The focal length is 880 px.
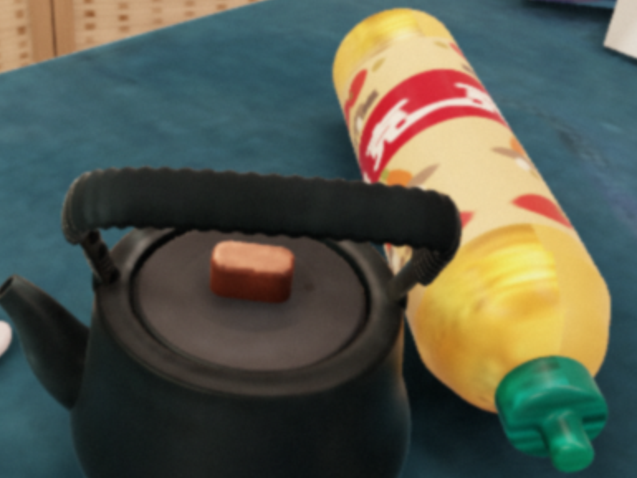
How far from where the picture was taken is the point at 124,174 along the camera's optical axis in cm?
15.5

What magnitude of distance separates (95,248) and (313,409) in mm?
60

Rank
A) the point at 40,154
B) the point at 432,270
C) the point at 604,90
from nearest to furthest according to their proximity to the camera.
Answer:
the point at 432,270, the point at 40,154, the point at 604,90

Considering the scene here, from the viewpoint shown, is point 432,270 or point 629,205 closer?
point 432,270

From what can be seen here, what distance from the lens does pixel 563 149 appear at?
431 mm

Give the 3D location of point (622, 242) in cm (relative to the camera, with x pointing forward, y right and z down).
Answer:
(37.2, 12.4, 0.1)

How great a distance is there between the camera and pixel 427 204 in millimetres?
160

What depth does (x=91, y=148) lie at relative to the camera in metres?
0.388

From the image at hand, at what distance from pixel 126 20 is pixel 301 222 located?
110.3cm

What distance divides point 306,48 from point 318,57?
0.039 feet

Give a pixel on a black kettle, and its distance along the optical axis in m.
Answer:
(318, 468), 0.209 m

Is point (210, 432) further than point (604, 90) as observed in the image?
No

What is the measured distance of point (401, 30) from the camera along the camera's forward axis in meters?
0.383

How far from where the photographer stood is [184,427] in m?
0.198

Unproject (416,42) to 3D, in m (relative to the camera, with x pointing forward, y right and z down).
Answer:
(0.373, 0.041, -0.083)

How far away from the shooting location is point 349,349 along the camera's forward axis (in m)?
0.208

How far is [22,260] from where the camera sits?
32.0 centimetres

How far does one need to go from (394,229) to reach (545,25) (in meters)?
0.442
